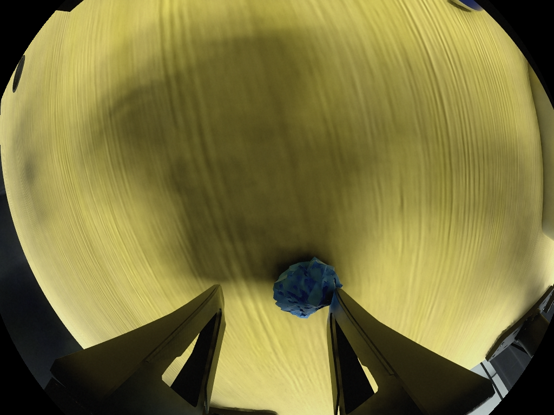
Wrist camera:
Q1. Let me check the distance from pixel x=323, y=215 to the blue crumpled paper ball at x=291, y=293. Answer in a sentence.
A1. The straight-line distance between pixel x=323, y=215 and the blue crumpled paper ball at x=291, y=293 is 39mm.

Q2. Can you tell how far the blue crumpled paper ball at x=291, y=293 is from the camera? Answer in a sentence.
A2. The distance from the camera to the blue crumpled paper ball at x=291, y=293 comes out to 88mm.

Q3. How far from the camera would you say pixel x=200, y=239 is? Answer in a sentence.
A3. Looking through the camera, pixel x=200, y=239 is about 101mm away.

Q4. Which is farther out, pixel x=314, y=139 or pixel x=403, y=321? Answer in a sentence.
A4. Of the two, pixel x=314, y=139 and pixel x=403, y=321, the farther is pixel x=403, y=321.

